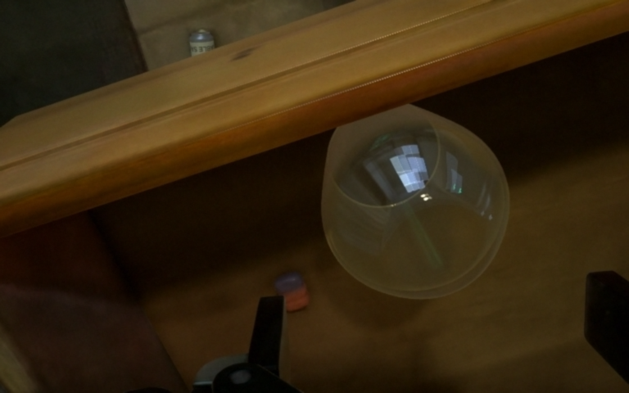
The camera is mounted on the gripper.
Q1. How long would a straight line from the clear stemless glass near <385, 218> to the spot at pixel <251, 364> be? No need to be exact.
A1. 12 cm

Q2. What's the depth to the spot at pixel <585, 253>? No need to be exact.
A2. 37 cm

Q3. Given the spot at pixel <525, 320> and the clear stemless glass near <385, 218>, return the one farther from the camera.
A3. the spot at pixel <525, 320>

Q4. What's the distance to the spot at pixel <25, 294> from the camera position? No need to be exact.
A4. 24 cm

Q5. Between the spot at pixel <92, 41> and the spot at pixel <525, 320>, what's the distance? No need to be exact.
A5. 78 cm

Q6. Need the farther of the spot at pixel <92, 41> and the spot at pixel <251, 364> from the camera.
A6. the spot at pixel <92, 41>

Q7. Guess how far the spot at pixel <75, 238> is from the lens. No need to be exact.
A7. 30 cm

